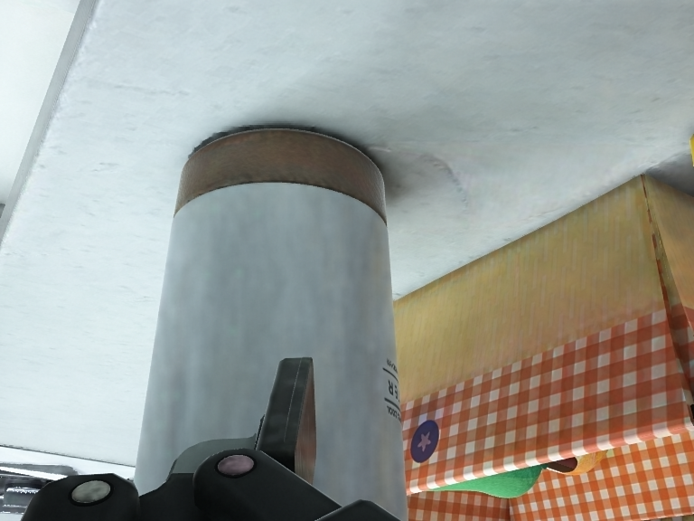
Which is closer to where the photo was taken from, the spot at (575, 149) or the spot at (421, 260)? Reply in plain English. Between the spot at (575, 149) and the spot at (421, 260), the one that comes first in depth is the spot at (575, 149).
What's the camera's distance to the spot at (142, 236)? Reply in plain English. Along the camera's viewing axis, the spot at (142, 236) is 0.345 m out.
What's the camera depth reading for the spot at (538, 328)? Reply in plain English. In camera coordinates, the spot at (538, 328) has a depth of 0.310 m.
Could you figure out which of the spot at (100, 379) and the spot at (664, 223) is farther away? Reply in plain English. In terms of distance to the camera, between the spot at (100, 379) and the spot at (664, 223) the larger belongs to the spot at (100, 379).
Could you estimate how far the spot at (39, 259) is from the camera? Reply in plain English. The camera's distance to the spot at (39, 259) comes out to 0.366 m.
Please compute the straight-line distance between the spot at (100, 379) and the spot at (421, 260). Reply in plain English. The straight-line distance between the spot at (100, 379) and the spot at (421, 260) is 0.271 m.
